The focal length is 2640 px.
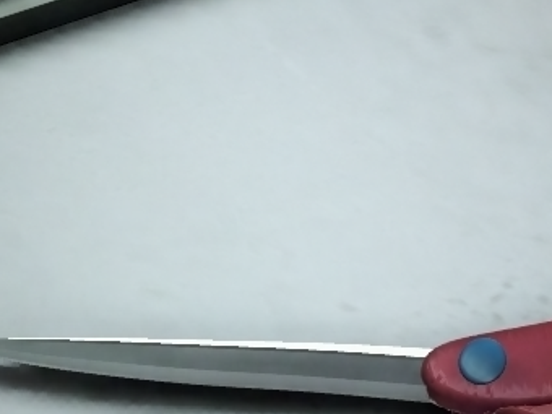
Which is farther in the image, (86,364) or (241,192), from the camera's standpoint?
(241,192)

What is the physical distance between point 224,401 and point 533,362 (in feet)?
0.18

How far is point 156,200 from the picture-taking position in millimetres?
507

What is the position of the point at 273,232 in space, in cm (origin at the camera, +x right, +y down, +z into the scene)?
(0.0, 0.5, 49.7)

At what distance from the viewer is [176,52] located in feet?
1.79

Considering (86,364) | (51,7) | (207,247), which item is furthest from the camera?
(51,7)

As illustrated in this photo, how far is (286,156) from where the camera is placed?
51.6cm

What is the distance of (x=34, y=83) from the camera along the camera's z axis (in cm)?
53.9

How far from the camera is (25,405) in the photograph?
0.46 metres

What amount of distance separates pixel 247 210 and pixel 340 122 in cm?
3.3

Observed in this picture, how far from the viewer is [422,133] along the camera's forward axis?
52.0 cm

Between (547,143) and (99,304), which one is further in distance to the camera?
(547,143)

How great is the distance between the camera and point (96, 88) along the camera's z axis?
537 mm

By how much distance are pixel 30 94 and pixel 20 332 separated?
2.90 inches

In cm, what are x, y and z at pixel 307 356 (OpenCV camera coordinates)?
(0.6, 2.6, 46.1)

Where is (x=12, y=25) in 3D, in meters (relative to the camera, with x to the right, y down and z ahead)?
(-0.055, -0.038, 0.547)

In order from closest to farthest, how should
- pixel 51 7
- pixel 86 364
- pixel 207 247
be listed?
pixel 86 364 → pixel 207 247 → pixel 51 7

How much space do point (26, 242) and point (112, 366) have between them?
0.05m

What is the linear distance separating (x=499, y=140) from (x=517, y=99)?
0.01m

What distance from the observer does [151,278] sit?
1.602 ft

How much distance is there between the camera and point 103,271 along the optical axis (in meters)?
0.49
